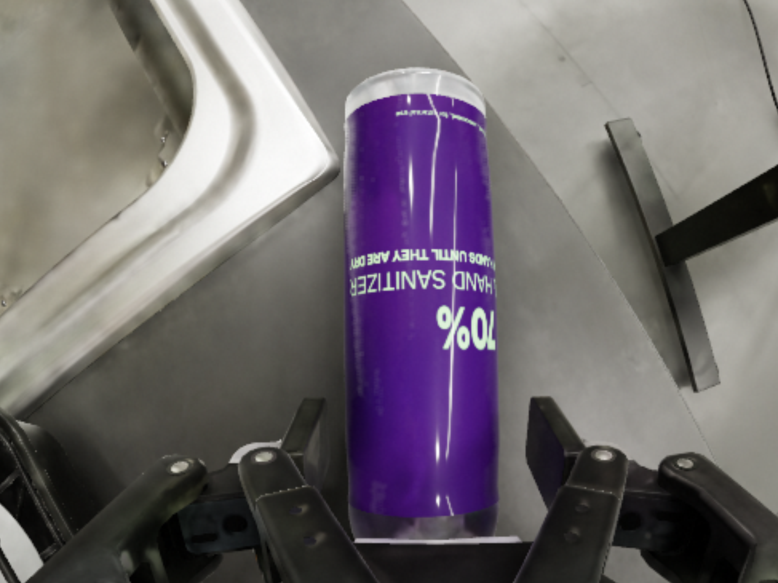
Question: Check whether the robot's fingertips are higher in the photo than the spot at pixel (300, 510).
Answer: Yes

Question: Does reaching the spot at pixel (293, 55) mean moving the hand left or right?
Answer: Left

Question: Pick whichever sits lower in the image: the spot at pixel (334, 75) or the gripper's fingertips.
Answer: The gripper's fingertips

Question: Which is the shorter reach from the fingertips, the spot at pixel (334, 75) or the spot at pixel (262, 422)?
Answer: The spot at pixel (262, 422)

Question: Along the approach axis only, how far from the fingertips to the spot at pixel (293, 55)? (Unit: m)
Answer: 0.071 m

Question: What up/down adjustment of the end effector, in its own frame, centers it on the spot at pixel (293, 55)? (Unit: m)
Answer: 0.127 m up

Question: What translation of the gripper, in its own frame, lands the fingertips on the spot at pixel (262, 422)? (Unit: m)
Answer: 0.059 m left, 0.012 m down, 0.021 m forward

